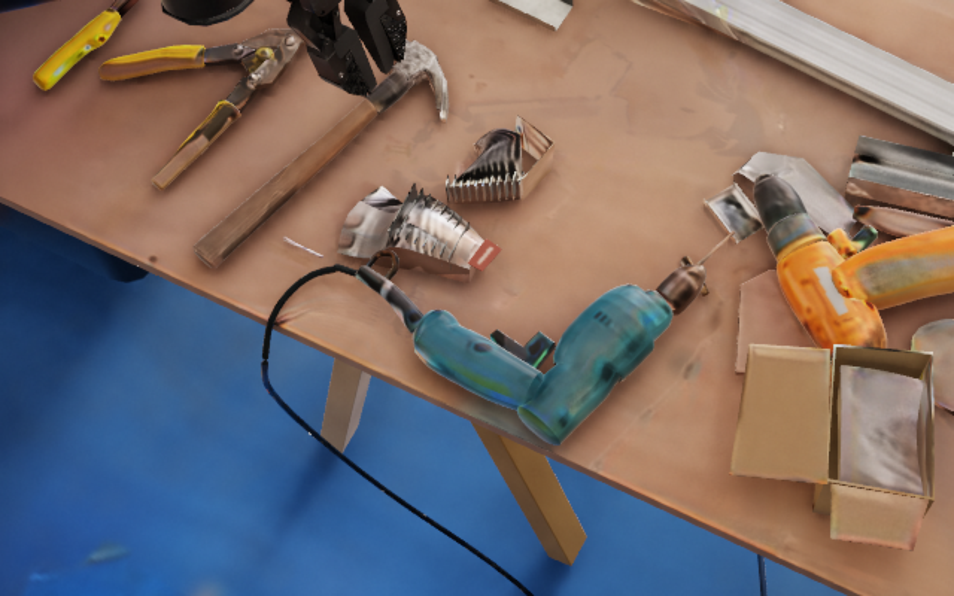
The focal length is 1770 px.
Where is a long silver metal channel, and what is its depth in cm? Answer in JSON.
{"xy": [810, 43], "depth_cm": 170.0}
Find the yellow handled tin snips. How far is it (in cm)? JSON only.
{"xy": [278, 55], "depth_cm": 175.5}
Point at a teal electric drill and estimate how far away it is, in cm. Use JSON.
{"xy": [594, 344], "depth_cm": 155.9}
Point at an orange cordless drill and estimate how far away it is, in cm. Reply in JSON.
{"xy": [831, 295], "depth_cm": 156.5}
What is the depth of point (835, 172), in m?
1.683
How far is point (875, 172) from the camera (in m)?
1.677
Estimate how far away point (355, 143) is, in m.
1.729
